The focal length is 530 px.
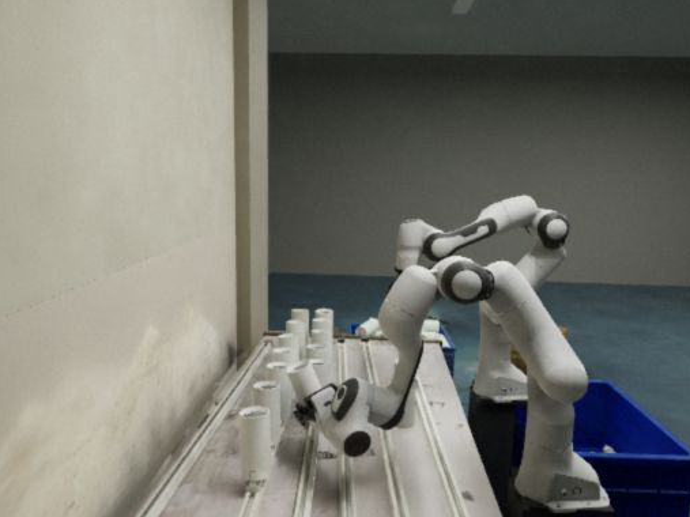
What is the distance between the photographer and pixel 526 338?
1.251 m

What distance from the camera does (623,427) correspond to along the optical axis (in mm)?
2002

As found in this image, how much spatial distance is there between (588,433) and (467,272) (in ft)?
4.652

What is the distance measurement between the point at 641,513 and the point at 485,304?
0.794 meters

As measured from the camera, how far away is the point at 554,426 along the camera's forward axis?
1.276m

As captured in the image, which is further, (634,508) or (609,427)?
(609,427)

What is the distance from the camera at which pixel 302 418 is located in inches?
56.97

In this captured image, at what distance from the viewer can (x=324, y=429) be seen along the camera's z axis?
1340 millimetres

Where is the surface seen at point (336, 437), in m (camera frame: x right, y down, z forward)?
(-0.020, 0.430, 1.267)

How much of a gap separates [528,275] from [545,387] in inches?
26.88

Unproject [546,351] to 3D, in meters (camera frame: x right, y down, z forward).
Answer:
(0.470, 0.217, 1.227)

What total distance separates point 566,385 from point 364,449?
1.606 feet

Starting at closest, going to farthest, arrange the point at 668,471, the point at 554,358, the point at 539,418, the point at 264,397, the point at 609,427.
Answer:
1. the point at 554,358
2. the point at 539,418
3. the point at 264,397
4. the point at 668,471
5. the point at 609,427

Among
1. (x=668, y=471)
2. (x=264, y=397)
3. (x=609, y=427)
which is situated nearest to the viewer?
(x=264, y=397)

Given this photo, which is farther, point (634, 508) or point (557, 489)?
point (634, 508)

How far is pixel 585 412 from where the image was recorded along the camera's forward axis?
217.2 cm

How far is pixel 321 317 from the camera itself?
2.240 metres

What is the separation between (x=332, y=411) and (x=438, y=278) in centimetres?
42.1

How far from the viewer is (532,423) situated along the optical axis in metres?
1.310

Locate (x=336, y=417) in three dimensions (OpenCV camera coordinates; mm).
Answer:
(-20, 388, 1288)

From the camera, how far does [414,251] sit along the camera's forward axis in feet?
6.063

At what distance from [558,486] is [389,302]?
611 millimetres

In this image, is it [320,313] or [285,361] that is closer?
[285,361]
